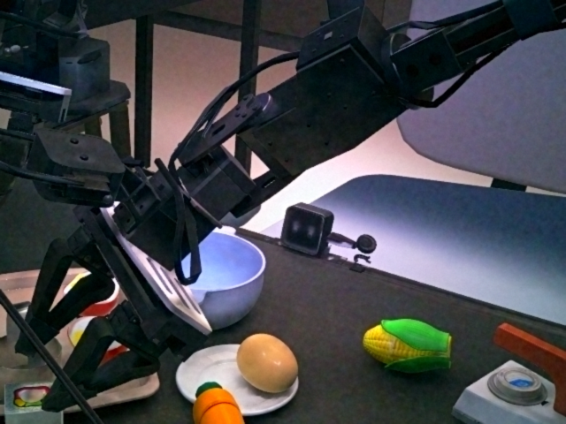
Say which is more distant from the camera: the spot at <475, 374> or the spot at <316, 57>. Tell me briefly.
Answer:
That would be the spot at <475, 374>.
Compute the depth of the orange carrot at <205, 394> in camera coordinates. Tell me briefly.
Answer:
It's 747 mm away.
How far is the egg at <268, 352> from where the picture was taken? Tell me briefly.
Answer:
I'd say 792 mm.
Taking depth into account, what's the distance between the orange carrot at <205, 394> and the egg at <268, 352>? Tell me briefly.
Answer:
Roughly 70 mm in a straight line.
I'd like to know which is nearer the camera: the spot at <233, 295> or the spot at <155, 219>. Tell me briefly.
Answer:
The nearer one is the spot at <155, 219>.
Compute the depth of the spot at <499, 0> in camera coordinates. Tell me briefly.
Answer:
The camera is 544 mm from the spot at <499, 0>.
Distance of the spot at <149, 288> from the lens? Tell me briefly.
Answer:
649 mm.
